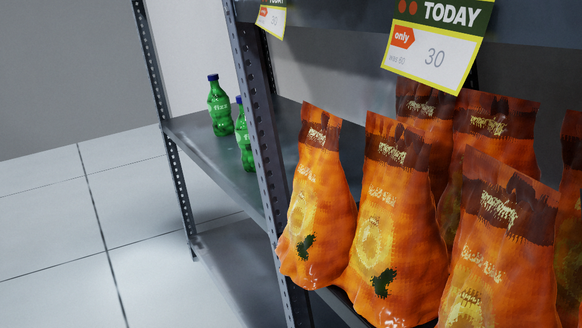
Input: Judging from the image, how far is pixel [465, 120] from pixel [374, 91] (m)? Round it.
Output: The direct distance between pixel [465, 120] and pixel [374, 91] works out to 0.7 m.
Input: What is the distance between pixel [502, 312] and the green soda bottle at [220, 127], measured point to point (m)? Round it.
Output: The vector from pixel [502, 312] to the green soda bottle at [220, 127] has a length of 1.3 m.
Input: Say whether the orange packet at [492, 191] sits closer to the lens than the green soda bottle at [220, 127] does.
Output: yep
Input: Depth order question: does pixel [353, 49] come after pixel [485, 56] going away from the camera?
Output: yep
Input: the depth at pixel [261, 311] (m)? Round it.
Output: The depth of pixel [261, 311] is 1.7 m.
